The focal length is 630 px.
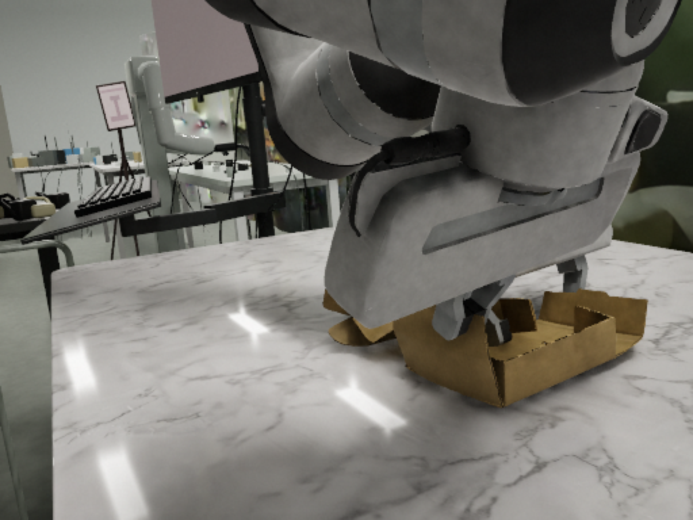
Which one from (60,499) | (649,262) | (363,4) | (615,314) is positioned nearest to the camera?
(363,4)

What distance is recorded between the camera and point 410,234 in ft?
0.913

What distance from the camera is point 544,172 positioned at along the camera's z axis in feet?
0.927

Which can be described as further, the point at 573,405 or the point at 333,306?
the point at 333,306

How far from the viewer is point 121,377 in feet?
1.635

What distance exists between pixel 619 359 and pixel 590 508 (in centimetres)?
19.0

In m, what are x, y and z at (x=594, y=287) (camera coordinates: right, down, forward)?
(0.251, 0.028, 0.636)

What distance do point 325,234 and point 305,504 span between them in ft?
2.531

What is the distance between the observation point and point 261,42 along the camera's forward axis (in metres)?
0.524

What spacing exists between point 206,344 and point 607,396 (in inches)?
13.01

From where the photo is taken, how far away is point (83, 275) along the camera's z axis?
35.21 inches

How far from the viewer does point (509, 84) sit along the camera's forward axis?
0.617 feet

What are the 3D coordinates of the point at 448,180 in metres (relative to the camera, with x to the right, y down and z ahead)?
(0.046, -0.035, 0.282)

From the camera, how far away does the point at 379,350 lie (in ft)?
1.679

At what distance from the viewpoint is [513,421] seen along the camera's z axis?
377 mm

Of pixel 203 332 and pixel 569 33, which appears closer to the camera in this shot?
pixel 569 33

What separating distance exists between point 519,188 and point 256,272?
0.562m

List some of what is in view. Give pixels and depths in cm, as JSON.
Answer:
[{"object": "keyboard", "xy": [103, 199], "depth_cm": 111.1}]
